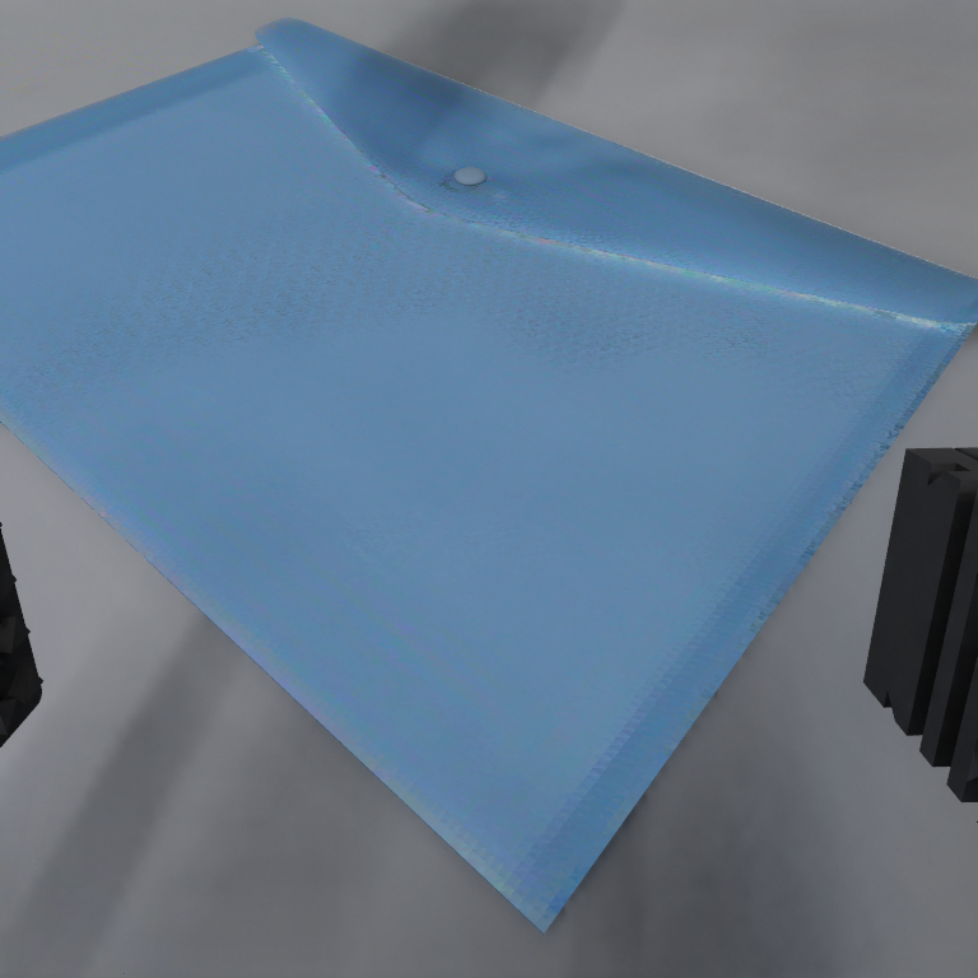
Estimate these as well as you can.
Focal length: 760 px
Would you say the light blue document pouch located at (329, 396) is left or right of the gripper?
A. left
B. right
A
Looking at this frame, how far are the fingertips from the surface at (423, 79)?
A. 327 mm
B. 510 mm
A
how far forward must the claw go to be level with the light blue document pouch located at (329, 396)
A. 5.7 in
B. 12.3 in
A
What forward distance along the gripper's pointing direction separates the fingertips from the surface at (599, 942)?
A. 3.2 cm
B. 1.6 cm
A
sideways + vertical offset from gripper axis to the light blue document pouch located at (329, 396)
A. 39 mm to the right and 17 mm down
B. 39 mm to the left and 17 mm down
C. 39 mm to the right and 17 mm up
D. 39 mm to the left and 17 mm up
B
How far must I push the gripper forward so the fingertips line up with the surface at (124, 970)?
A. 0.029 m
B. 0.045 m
A
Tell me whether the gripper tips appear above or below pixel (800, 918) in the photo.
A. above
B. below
A
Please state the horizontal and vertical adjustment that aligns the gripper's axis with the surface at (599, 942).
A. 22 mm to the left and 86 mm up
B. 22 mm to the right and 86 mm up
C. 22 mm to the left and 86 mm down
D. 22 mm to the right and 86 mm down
D
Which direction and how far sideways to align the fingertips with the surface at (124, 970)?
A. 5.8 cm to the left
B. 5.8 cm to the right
A
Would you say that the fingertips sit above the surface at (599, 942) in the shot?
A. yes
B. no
A
